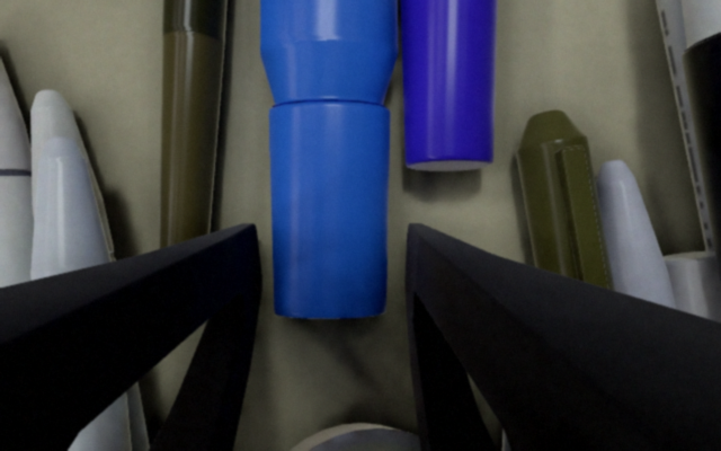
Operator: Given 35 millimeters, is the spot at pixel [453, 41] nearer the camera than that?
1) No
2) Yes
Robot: 1
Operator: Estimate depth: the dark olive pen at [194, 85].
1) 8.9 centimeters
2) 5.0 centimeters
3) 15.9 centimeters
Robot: 1
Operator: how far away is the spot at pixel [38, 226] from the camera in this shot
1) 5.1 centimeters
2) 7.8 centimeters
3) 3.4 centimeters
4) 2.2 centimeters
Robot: 2
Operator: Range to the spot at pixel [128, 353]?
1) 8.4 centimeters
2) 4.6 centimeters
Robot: 2
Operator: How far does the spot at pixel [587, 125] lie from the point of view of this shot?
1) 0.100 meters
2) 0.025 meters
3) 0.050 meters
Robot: 1
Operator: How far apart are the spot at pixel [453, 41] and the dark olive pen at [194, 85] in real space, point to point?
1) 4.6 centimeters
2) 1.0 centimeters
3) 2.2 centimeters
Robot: 1
